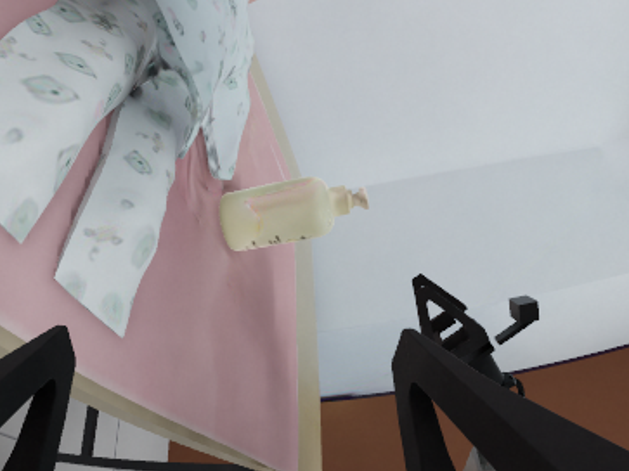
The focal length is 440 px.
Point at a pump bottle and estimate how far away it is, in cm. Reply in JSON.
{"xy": [298, 213], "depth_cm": 48.8}
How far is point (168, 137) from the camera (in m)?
0.325
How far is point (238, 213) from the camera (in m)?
0.505
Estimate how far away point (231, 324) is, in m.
0.497
